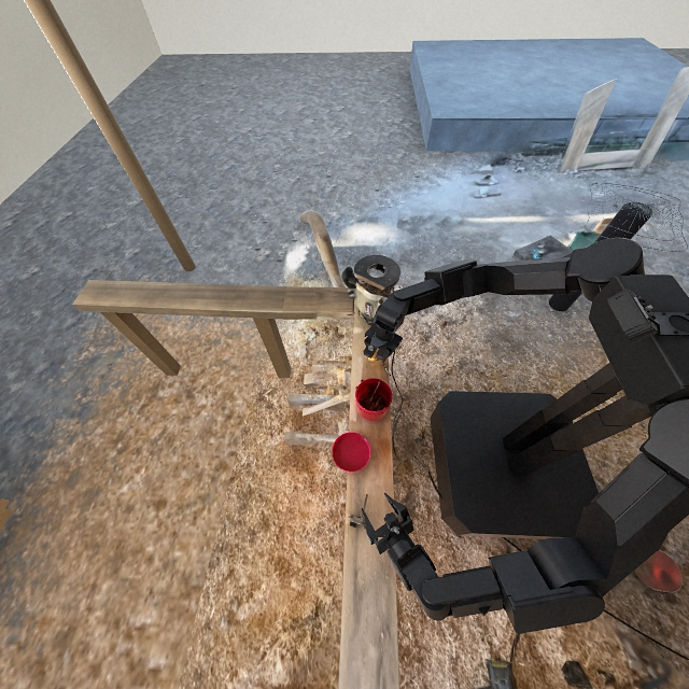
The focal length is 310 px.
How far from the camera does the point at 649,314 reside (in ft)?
1.759

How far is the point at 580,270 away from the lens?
0.737m

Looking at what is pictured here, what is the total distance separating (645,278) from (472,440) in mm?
960

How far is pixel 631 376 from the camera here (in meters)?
0.619

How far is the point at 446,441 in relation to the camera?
1.421m

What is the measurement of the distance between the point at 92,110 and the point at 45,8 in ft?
1.134

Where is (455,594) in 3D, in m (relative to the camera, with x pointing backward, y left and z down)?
(-0.618, -0.219, 0.491)

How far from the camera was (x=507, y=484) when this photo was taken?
51.91 inches

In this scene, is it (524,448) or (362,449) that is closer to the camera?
(362,449)

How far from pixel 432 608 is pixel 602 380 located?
2.357 ft

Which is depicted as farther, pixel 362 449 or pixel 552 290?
pixel 362 449

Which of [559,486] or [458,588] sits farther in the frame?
[559,486]

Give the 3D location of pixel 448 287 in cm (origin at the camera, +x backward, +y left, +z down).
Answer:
(-94.4, -31.2, -17.0)

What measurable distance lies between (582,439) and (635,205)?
136.7 centimetres

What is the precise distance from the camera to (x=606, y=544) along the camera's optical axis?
0.576 m

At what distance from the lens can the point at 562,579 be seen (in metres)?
0.588

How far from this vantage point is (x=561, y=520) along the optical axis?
4.081ft
